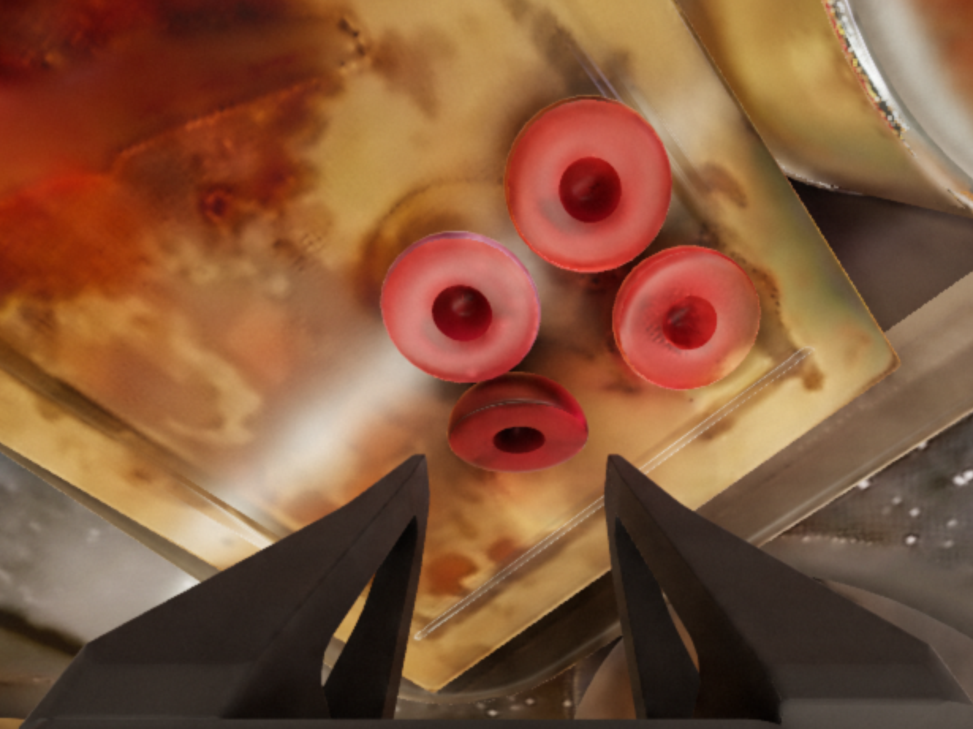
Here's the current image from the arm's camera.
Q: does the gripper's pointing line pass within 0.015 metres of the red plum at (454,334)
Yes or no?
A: no
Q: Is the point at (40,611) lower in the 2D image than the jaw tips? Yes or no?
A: yes
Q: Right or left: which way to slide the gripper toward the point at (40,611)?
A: left
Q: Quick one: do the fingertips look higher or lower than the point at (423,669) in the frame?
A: higher
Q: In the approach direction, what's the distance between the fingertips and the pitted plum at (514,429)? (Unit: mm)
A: 14 millimetres
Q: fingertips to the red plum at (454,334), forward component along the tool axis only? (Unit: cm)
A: 0.9 centimetres
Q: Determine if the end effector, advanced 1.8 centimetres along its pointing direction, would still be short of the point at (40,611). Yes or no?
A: yes
